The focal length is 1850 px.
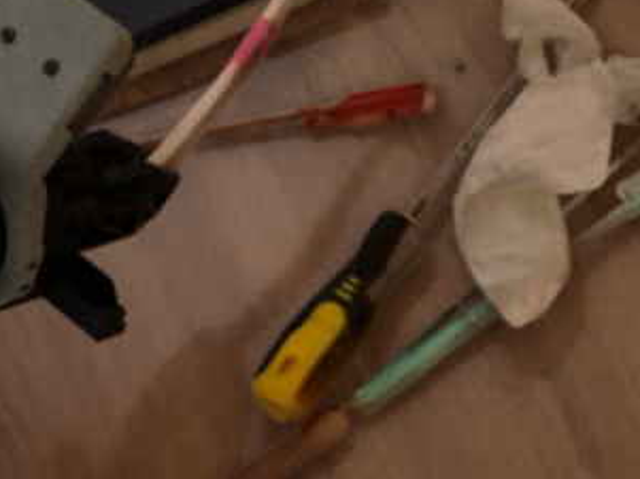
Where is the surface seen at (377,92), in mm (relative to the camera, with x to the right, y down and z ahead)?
(25, -63, 799)

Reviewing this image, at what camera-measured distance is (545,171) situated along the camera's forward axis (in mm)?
757

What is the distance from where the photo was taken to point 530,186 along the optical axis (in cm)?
75.3

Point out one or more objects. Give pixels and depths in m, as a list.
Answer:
- green toothbrush (439,343): 0.744 m
- red screwdriver (405,107): 0.797 m
- white crumpled tissue (579,92): 0.772 m

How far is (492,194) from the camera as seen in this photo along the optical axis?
756 millimetres

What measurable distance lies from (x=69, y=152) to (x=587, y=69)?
0.814 feet

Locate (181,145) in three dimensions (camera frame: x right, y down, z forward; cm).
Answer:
(-5.4, -3.6, 71.9)

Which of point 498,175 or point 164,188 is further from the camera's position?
point 498,175

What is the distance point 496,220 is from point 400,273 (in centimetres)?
4.4

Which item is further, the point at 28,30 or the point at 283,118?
the point at 283,118

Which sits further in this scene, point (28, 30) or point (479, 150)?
point (479, 150)

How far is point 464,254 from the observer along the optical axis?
0.754 meters

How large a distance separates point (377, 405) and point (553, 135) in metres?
0.132

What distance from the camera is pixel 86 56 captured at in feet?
1.970

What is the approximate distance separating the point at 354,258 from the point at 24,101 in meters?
0.195

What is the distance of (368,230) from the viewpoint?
762 mm

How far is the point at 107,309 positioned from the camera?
2.094 ft

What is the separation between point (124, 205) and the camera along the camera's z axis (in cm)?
67.3
